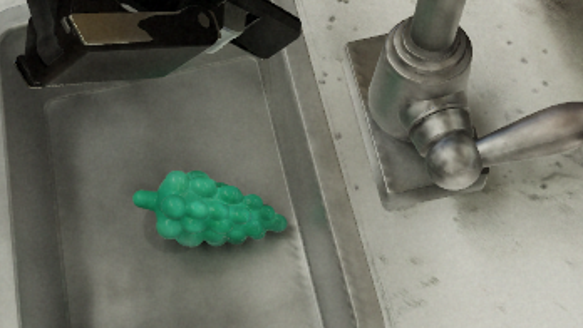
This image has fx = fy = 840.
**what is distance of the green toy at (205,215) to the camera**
458 mm.

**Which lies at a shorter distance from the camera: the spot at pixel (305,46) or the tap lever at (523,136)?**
The tap lever at (523,136).

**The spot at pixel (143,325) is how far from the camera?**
467 mm.

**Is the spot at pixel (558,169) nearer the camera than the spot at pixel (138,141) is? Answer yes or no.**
Yes.

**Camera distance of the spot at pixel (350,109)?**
450 mm.

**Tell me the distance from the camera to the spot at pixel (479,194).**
426 mm.

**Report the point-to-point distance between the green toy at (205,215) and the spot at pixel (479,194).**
143 mm.

